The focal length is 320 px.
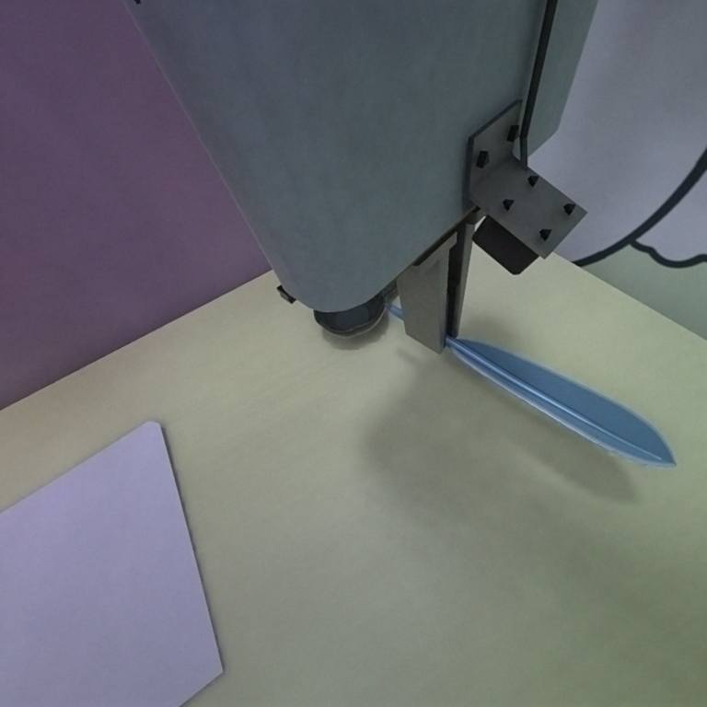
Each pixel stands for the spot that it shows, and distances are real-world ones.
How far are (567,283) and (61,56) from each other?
417mm

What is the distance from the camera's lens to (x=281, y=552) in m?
0.208

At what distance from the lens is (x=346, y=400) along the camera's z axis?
26.1cm

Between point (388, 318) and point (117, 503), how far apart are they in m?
0.269

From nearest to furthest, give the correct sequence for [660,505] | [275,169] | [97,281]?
[275,169], [660,505], [97,281]

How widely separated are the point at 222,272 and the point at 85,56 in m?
0.182

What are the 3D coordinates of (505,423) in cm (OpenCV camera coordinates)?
(10.9, 5.0, 22.6)

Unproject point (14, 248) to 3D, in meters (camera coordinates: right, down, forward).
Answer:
(-0.280, -0.087, 0.261)

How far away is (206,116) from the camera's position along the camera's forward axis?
65mm

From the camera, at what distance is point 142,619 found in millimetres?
201

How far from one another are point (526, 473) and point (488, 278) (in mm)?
180

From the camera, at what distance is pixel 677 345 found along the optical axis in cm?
23.3

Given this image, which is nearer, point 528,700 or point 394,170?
point 394,170

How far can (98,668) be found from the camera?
0.191 m

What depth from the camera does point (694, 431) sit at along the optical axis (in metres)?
0.200

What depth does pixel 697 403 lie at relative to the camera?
8.22 inches

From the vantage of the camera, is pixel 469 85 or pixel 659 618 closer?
pixel 469 85

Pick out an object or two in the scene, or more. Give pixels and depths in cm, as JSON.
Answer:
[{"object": "blue quill pen", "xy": [604, 424], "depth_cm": 16.5}]
